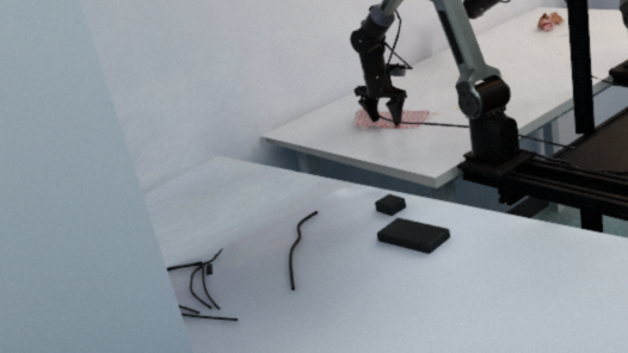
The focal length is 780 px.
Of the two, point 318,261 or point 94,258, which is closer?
point 94,258

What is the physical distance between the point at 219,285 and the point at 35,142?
588 mm

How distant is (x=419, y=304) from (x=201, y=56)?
0.956 m

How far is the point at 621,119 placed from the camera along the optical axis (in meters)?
1.731

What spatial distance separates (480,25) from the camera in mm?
2509

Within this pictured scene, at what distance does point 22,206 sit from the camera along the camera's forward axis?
0.847m

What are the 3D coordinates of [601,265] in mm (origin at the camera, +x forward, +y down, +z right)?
(1186, 137, 443)

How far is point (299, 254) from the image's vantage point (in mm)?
1412

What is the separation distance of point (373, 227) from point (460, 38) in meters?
0.419

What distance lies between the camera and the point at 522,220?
4.470 ft

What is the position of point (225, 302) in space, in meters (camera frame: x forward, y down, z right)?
(1.312, 0.212, -0.150)

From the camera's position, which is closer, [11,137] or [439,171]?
[11,137]

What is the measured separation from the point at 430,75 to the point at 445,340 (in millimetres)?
1249

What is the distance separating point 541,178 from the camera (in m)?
1.495

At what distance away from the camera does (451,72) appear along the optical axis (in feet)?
7.257

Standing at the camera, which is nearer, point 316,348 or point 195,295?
point 316,348

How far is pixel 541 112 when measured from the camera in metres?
1.799

